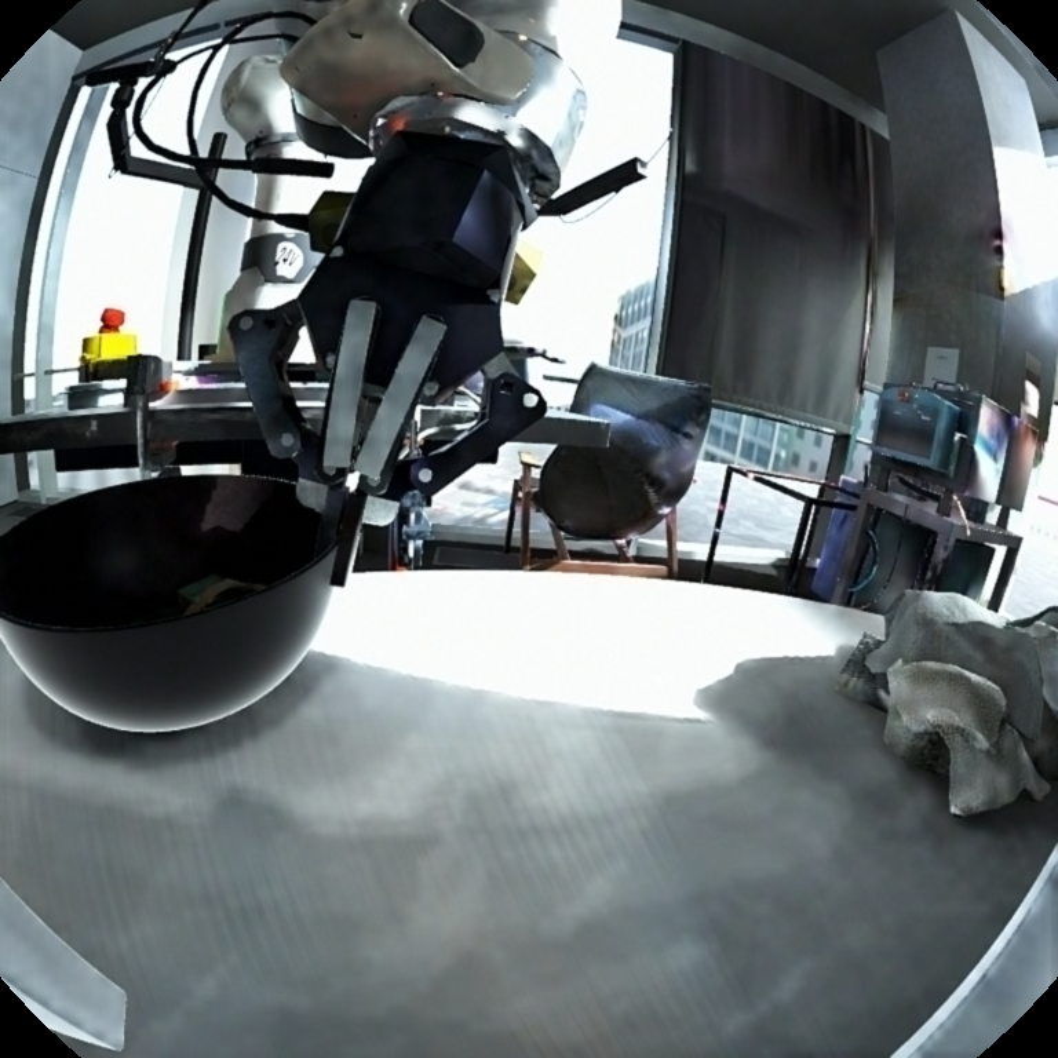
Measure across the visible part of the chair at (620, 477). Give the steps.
Actual span ≈ 69.9 cm
Edges: (519, 457), (686, 491)
Apparent span = √((686 − 519)² + (491 − 457)²) = 170 px
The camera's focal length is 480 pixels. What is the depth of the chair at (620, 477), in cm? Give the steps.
Depth = focal length × actual span ÷ apparent span = 480 × 69.9 ÷ 170 = 197.4 cm
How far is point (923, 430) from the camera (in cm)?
108.2
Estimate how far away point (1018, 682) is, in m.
0.127
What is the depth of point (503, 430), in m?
0.173
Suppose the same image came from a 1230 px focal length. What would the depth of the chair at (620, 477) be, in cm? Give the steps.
Depth = focal length × actual span ÷ apparent span = 1230 × 69.9 ÷ 170 = 505.7 cm
